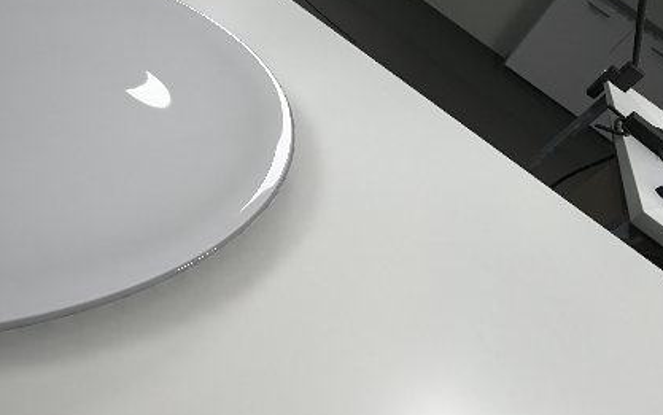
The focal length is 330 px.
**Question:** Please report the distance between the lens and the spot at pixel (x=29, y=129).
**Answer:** About 20.9 centimeters.

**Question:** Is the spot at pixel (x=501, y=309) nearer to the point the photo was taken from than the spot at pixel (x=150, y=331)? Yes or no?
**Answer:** no

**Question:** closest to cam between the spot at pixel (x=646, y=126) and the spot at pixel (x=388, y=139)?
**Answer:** The closer one is the spot at pixel (x=388, y=139).

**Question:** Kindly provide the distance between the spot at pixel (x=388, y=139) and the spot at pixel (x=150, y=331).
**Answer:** They're about 24.8 centimeters apart.

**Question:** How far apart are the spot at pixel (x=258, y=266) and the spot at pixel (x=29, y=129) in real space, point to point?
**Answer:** Estimated: 14.4 centimeters.

